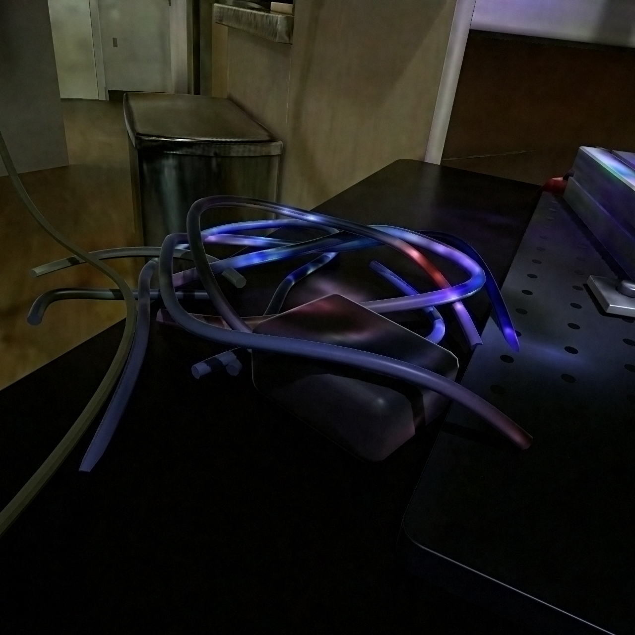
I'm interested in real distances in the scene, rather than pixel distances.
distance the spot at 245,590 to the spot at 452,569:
56 millimetres.
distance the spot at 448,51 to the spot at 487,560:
526 millimetres.
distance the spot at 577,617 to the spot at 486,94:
1140 millimetres.
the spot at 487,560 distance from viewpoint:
144 millimetres.
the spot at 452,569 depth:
144 millimetres.
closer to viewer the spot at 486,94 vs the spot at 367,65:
The spot at 367,65.
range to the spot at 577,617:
132 millimetres.
